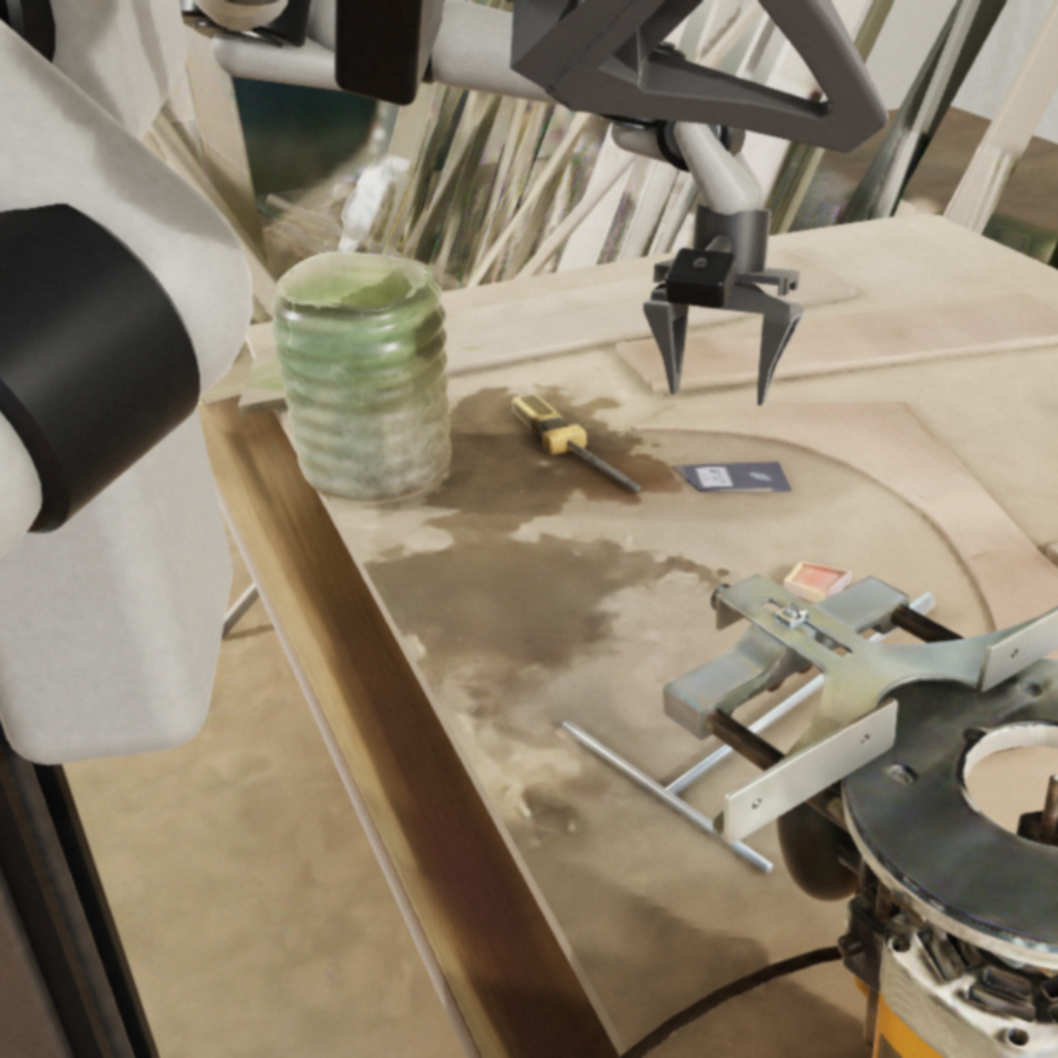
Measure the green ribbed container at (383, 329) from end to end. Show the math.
Actual size: about 23.3 cm
Edge pixels: (355, 252), (366, 504)
Size in the image = sqrt((366 - 355)^2 + (504 - 252)^2) = 252 px
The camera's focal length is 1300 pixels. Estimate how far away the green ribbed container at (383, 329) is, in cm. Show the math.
Distance from the camera = focal length * actual size / size in the image = 1300 * 23.3 / 252 = 120.2 cm
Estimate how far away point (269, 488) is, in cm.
127.2
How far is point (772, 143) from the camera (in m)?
2.20
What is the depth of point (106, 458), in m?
0.38
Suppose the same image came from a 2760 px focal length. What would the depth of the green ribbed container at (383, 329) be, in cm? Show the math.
Distance from the camera = focal length * actual size / size in the image = 2760 * 23.3 / 252 = 255.2 cm
